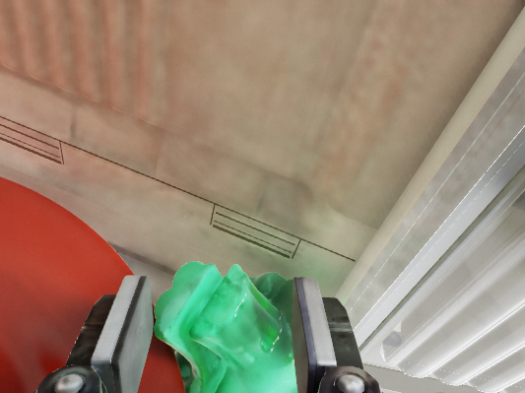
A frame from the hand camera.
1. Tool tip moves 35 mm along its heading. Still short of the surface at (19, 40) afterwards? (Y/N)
Y
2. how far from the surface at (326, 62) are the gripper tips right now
~75 mm
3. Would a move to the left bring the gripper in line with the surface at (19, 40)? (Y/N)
Y
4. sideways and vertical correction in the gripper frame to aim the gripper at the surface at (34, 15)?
60 mm left and 79 mm up
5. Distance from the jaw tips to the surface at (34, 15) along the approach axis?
~46 mm
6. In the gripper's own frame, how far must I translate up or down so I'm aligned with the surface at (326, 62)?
68 mm up
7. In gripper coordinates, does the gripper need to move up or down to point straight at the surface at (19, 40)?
up
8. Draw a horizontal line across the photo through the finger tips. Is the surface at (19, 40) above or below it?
above
